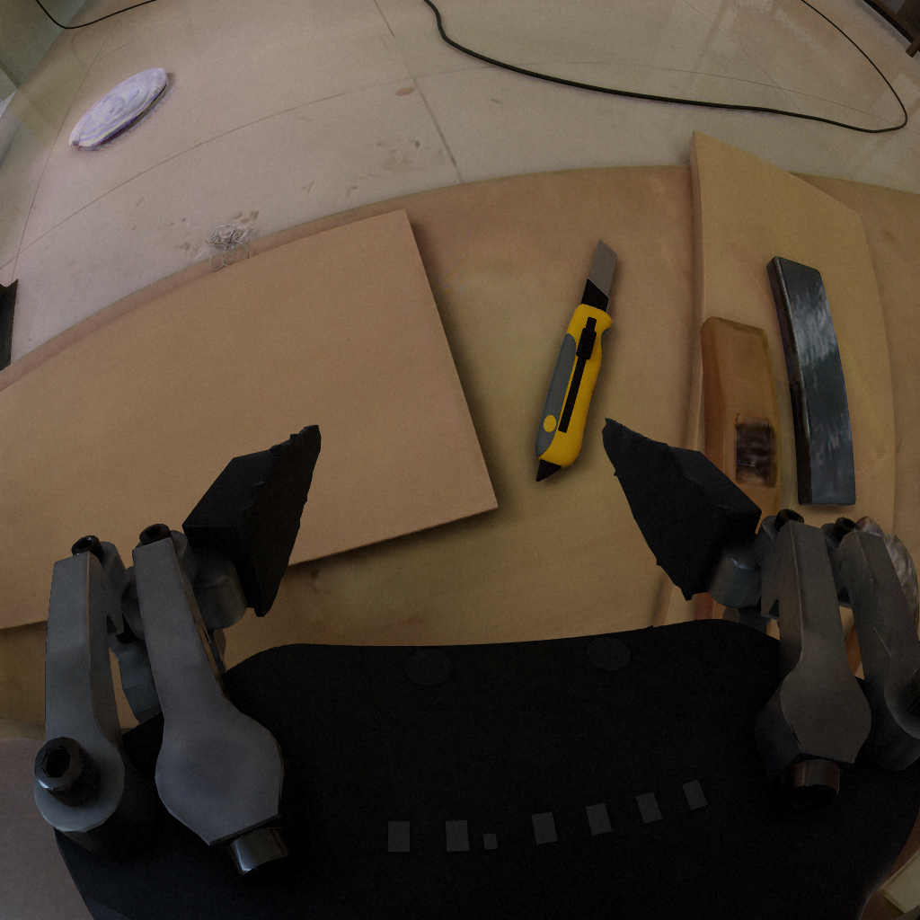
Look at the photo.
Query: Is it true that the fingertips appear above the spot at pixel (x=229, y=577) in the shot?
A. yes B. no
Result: A
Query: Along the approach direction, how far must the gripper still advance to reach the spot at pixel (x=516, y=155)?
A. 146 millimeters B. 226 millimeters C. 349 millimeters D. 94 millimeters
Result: C
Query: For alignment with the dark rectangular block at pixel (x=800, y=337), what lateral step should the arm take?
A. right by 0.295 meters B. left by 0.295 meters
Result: A
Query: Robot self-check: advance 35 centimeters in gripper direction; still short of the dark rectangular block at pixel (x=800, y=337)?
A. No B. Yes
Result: A
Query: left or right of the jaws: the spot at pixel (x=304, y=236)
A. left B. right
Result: A
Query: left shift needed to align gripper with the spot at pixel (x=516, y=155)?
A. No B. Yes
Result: A
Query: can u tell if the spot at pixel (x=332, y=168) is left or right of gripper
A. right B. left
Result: B
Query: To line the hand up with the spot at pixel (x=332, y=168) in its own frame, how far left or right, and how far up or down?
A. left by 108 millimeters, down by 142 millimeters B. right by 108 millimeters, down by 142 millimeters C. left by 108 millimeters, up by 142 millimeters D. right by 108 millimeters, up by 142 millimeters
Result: C
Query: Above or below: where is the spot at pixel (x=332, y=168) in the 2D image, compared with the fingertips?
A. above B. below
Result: A
